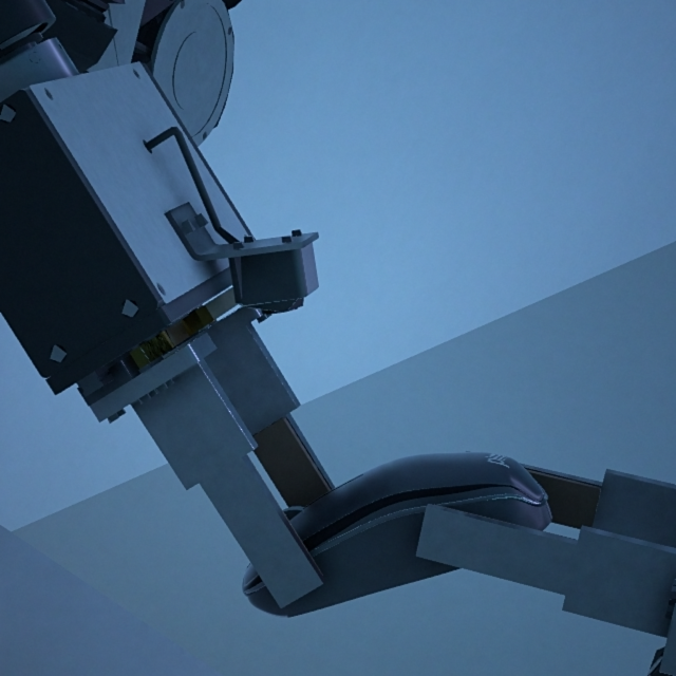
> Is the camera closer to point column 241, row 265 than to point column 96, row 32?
yes
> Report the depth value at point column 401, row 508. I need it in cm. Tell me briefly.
I'd say 82.5 centimeters.
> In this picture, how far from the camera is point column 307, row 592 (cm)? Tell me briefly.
82.2 centimeters from the camera.
